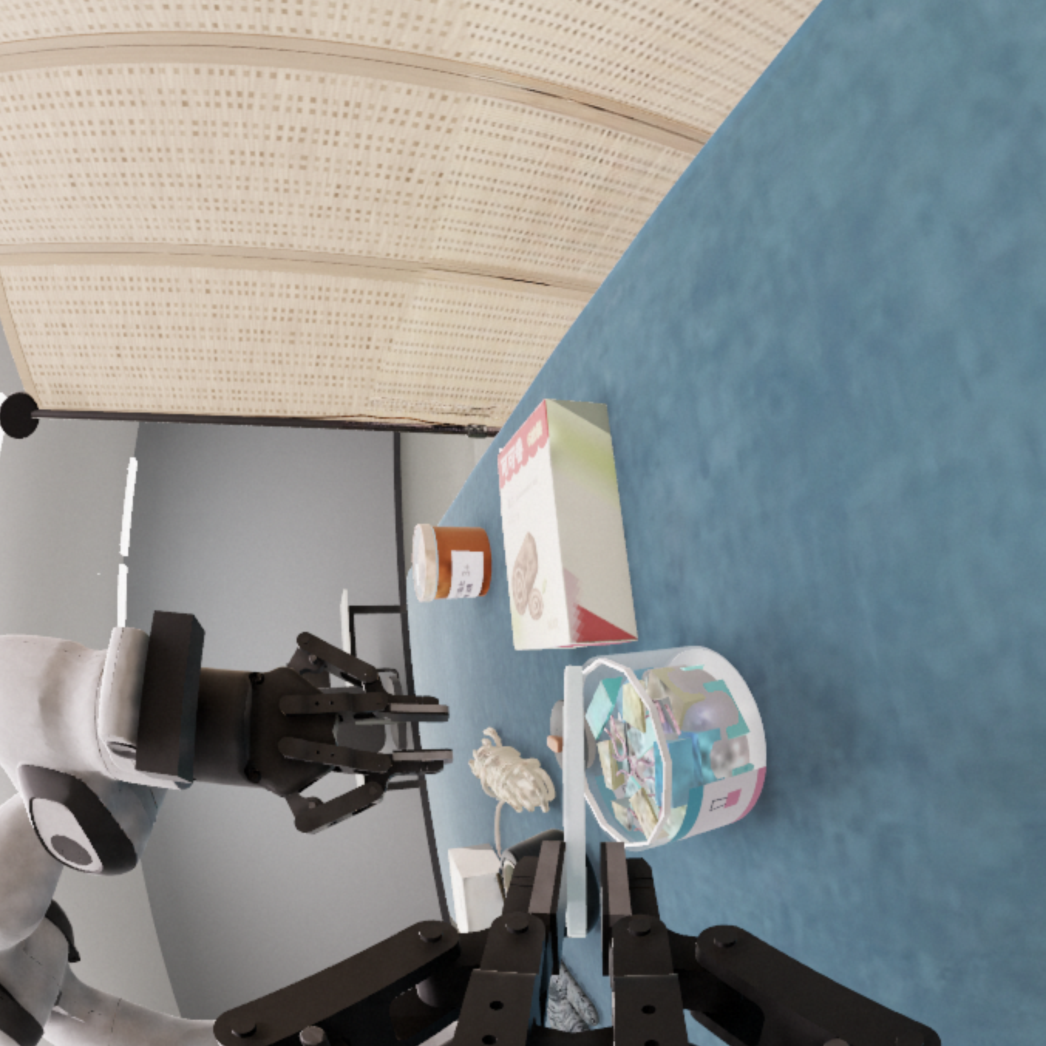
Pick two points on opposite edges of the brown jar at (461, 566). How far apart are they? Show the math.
True size ≈ 7.5 cm
Edge pixels: (460, 527), (462, 597)
Size in pixels = √((462 − 460)² + (597 − 527)²) = 70 px
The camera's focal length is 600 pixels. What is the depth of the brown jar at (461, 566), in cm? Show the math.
Distance = focal length × true size / size in pixels = 600 × 7.5 / 70 = 64.3 cm
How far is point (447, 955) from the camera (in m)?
0.092
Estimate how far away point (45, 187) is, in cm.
60.7
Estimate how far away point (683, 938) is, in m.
0.104
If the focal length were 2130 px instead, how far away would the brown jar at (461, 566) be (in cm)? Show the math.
Distance = focal length × true size / size in pixels = 2130 × 7.5 / 70 = 228.2 cm
